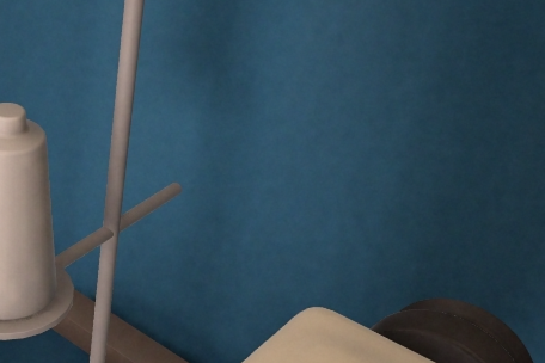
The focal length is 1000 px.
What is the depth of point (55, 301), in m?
0.623
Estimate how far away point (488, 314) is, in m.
0.430
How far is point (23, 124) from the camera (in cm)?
55.7
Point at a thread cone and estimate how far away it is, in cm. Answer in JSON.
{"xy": [5, 234], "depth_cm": 57.3}
